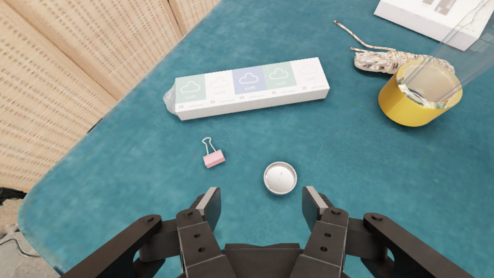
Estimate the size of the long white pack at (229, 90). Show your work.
Actual size ≈ 30.3 cm
Edges: (164, 101), (325, 76)
Apparent size = sqrt((325 - 164)^2 + (101 - 76)^2) = 163 px
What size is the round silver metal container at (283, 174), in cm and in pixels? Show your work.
Actual size ≈ 5.2 cm
Edges: (280, 161), (280, 195)
Apparent size = 195 - 161 = 34 px
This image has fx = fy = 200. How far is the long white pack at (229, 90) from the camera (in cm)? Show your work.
Depth = focal length * actual size / apparent size = 200 * 30.3 / 163 = 37.2 cm
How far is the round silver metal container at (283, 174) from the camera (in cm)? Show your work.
Depth = focal length * actual size / apparent size = 200 * 5.2 / 34 = 30.6 cm
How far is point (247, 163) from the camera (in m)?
0.332
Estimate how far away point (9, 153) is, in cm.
62.4
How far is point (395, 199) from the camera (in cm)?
30.2
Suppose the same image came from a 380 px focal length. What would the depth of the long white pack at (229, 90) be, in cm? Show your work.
Depth = focal length * actual size / apparent size = 380 * 30.3 / 163 = 70.6 cm
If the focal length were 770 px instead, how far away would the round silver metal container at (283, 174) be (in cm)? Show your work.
Depth = focal length * actual size / apparent size = 770 * 5.2 / 34 = 117.8 cm
